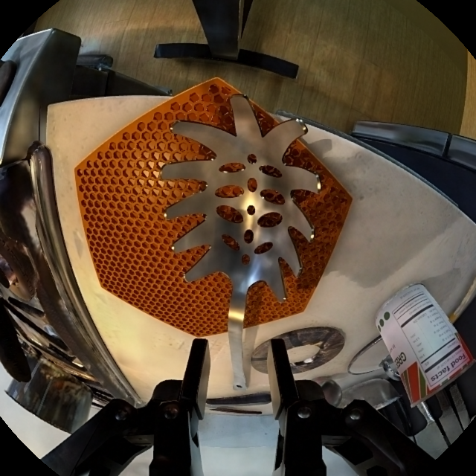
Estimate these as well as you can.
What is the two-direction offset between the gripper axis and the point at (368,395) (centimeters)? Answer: right 26.7 cm, down 30.1 cm
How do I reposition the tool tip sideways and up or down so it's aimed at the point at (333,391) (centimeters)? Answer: right 14.8 cm, down 21.0 cm
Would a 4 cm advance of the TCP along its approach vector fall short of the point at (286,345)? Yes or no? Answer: yes
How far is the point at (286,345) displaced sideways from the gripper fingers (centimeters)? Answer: right 5.0 cm
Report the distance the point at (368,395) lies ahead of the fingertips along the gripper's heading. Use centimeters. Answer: about 8.9 cm
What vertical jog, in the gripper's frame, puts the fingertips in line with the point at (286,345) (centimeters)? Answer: down 7.3 cm
